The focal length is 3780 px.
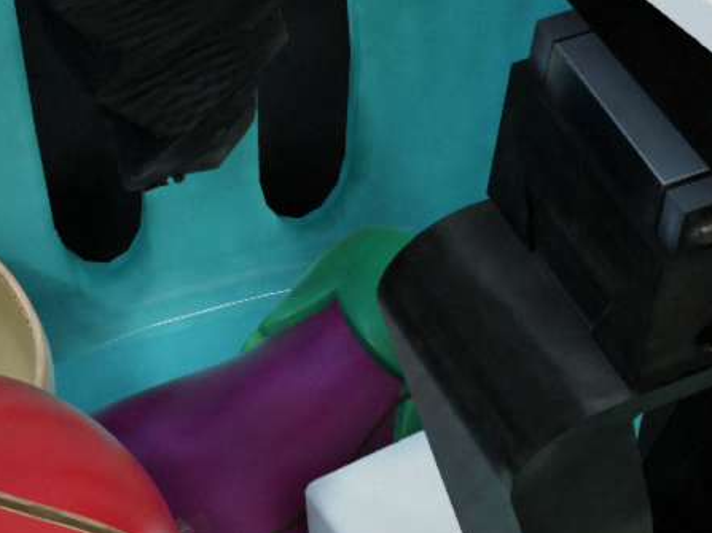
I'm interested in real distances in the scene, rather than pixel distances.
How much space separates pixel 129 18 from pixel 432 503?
5.72 inches

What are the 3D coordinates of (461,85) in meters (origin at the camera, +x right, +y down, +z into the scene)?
(0.015, -0.025, 0.529)

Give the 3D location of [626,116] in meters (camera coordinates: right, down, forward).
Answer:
(0.017, -0.010, 0.243)

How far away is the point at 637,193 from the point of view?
0.242m

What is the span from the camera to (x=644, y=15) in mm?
239

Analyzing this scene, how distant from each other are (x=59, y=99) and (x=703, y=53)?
343 millimetres

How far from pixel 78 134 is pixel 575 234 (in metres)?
0.323

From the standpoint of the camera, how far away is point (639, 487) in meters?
0.263

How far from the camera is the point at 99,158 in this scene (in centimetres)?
56.4

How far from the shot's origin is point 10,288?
0.503 m

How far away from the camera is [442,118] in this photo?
534 mm

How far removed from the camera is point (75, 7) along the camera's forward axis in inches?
13.41

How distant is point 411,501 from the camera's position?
18.76 inches

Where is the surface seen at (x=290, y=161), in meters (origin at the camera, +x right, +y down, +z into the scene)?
(-0.010, -0.016, 0.564)

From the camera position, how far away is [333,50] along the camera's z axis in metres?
0.578
